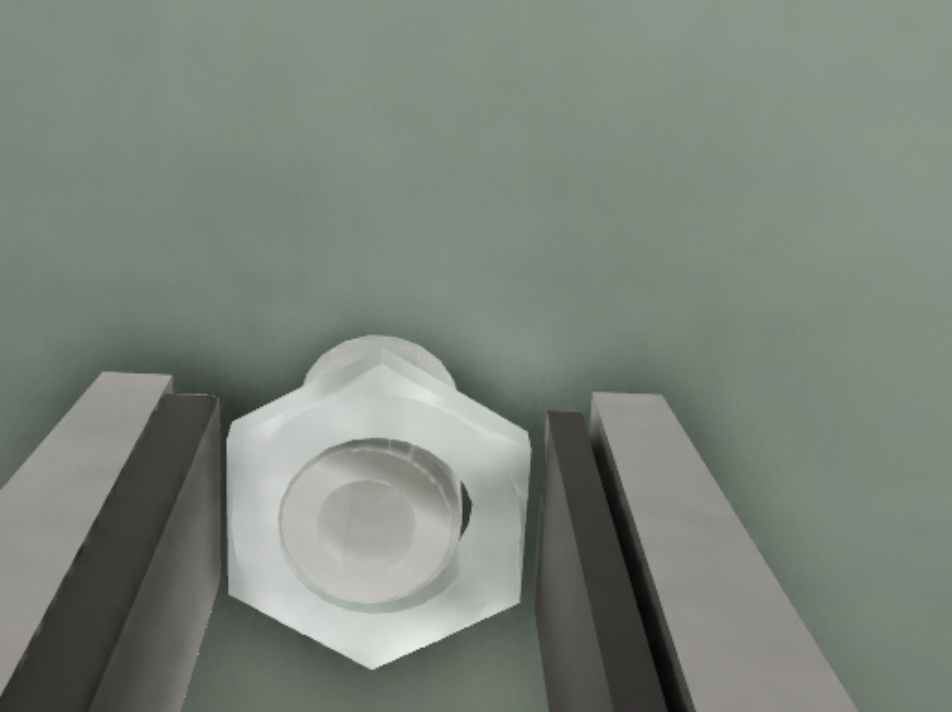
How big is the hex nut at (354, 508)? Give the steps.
Physical size ≈ 1.7 cm
Edges: (226, 508), (526, 508)
Size in pixels = 526 − 226 = 300 px
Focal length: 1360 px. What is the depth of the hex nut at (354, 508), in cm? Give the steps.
Depth = focal length × physical size ÷ size in pixels = 1360 × 1.7 ÷ 300 = 7.7 cm
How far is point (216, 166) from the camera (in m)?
0.089
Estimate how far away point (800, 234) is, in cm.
8.9
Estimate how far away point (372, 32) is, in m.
0.085
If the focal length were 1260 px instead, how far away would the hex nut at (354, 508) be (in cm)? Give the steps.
Depth = focal length × physical size ÷ size in pixels = 1260 × 1.7 ÷ 300 = 7.1 cm
